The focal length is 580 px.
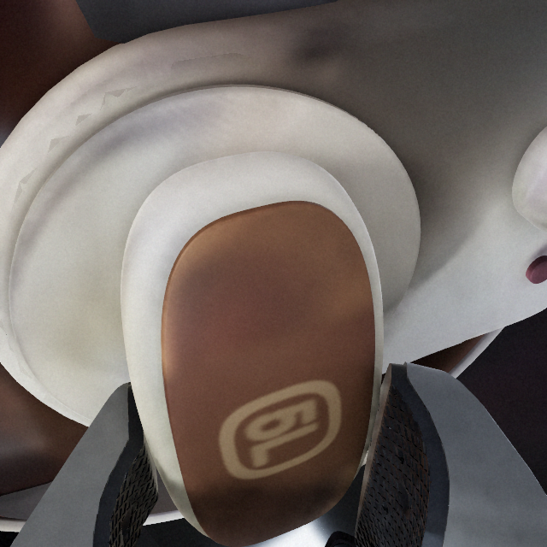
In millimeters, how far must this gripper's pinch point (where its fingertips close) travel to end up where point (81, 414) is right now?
46

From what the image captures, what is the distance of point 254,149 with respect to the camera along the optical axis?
110 millimetres

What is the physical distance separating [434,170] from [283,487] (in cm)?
7.6

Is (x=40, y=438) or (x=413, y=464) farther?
(x=40, y=438)

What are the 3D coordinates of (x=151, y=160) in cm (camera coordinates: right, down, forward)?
(-2.2, -2.0, 10.5)

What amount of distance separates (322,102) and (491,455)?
0.069 metres

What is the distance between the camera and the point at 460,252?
0.150m

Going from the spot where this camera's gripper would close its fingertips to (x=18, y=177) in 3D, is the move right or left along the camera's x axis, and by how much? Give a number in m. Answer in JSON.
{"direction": "left", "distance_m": 0.044}

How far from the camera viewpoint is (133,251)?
0.083 m

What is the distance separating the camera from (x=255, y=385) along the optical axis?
94 mm

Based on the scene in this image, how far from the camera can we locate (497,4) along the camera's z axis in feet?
0.390

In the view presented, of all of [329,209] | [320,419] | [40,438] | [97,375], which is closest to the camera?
[329,209]

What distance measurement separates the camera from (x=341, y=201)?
3.41 inches

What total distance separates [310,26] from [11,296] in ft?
0.253

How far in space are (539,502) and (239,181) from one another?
0.191ft

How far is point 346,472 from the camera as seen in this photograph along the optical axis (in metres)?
0.123

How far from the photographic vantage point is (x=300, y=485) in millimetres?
117

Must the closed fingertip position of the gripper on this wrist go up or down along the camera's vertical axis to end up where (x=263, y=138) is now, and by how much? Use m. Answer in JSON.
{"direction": "up", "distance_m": 0.048}

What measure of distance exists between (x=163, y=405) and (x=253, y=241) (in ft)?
0.102

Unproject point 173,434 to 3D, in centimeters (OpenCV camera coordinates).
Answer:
(-1.6, 2.6, 9.5)

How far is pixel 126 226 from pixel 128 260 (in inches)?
1.04

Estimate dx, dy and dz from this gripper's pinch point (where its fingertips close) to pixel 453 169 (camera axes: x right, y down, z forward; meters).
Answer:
(0.043, -0.047, 0.010)

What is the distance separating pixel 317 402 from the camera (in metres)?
0.101

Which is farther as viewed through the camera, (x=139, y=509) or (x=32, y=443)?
(x=32, y=443)

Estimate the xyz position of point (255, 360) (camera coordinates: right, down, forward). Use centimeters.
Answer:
(-0.3, 1.4, 9.1)

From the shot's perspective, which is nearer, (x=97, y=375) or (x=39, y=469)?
(x=97, y=375)

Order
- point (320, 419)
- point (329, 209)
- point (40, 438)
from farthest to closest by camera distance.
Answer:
1. point (40, 438)
2. point (320, 419)
3. point (329, 209)
